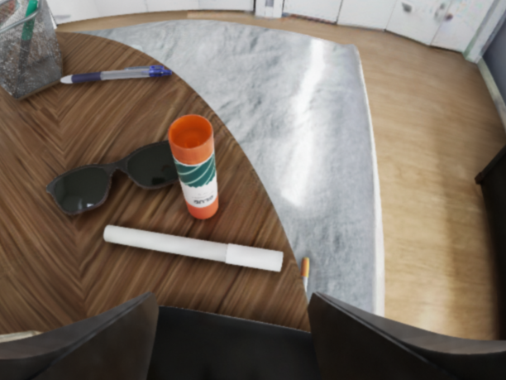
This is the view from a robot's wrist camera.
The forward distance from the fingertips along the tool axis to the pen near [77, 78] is 29 cm.
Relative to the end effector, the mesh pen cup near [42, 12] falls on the left.
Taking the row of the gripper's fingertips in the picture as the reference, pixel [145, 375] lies below it.
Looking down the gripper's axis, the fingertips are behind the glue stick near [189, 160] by 9 cm.
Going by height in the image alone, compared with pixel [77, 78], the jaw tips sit lower.
